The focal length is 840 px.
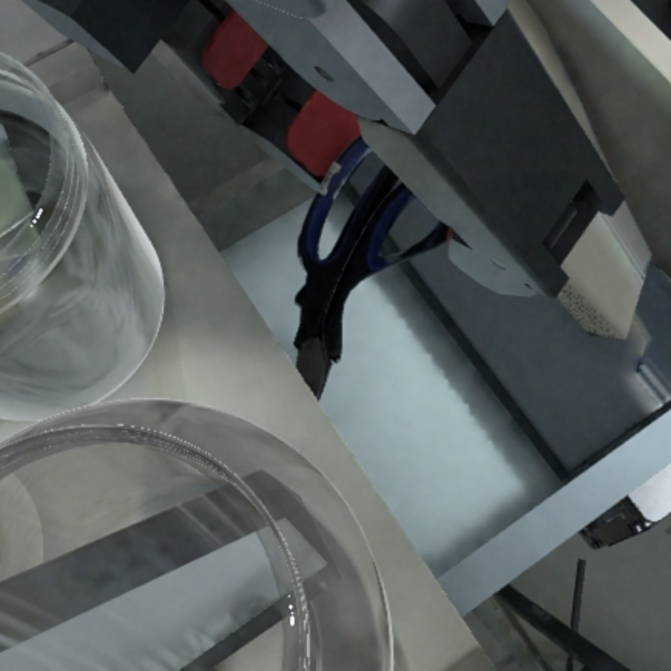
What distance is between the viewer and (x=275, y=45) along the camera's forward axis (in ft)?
0.664

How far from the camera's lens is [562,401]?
0.411m

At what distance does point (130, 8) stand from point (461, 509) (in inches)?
11.74

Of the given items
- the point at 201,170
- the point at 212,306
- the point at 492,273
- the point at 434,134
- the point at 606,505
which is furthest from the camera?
the point at 201,170

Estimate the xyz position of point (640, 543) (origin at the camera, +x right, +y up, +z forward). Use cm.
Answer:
(35.2, -23.9, 97.2)

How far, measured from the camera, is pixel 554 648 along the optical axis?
94.1cm

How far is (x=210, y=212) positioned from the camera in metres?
0.437

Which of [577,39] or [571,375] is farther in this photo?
[571,375]

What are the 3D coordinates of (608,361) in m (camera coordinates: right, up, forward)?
(0.136, -0.013, 0.417)

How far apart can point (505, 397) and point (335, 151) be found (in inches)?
6.00

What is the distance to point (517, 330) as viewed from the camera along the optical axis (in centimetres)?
42.5

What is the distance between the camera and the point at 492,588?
1.201ft

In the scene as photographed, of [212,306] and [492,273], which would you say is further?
[212,306]

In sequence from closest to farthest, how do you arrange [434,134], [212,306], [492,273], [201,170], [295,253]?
[434,134] → [492,273] → [212,306] → [295,253] → [201,170]

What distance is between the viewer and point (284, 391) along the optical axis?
11.87 inches

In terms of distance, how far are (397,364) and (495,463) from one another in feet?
0.237

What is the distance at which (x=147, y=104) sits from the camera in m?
1.215

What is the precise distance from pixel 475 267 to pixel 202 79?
124mm

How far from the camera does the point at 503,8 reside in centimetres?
19.4

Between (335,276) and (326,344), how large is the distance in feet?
0.094

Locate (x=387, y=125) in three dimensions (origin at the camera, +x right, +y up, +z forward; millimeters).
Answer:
(13, 51, 203)

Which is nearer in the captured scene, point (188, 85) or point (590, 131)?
point (188, 85)

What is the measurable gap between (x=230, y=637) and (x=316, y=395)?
13.6cm
